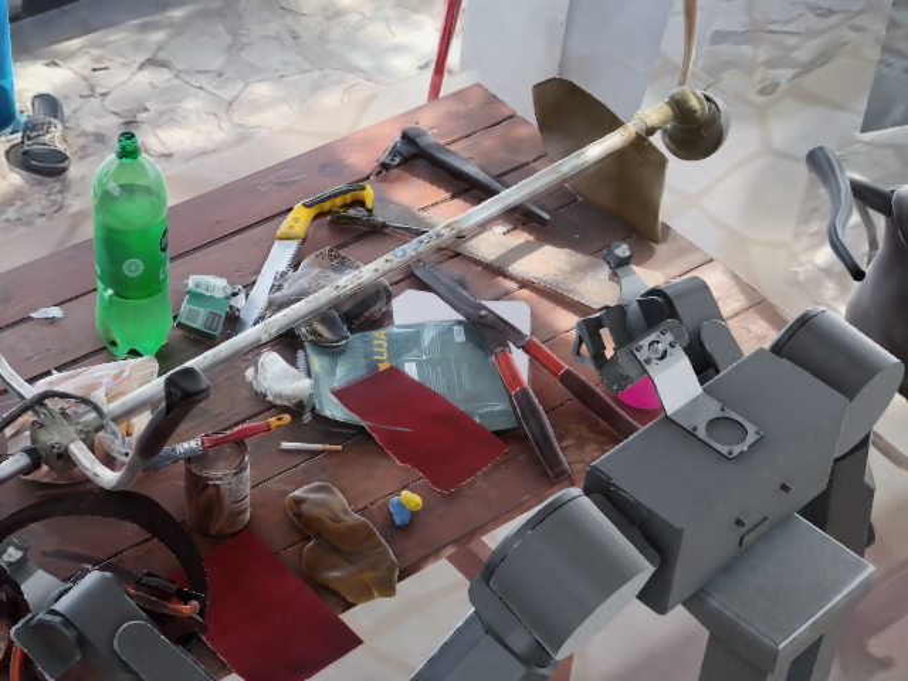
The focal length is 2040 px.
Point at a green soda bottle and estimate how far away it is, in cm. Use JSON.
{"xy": [134, 243], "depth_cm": 261.3}
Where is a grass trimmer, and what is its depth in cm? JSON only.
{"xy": [688, 126], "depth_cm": 309.4}
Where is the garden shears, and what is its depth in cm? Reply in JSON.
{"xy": [484, 319], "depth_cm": 281.0}
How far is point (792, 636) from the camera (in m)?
1.887
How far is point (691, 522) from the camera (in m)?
1.823
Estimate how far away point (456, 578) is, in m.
3.566
